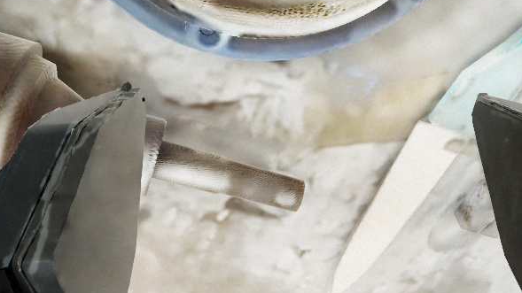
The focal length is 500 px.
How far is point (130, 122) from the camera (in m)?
0.090
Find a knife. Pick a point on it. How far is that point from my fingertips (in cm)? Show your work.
Where the fingertips would meet: pixel (305, 99), depth ≈ 10.4 cm
Knife: pixel (377, 223), depth ≈ 19.3 cm
Ahead = object depth − fingertip depth = 19.3 − 10.4 = 8.9 cm
Right of the fingertips ≈ 3.5 cm
Down from the fingertips ≈ 4.2 cm
Total distance = √(ahead² + right² + down²) = √(8.9² + 3.5² + 4.2²) = 10.4 cm
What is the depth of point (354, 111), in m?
0.172
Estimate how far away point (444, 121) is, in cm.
16.6
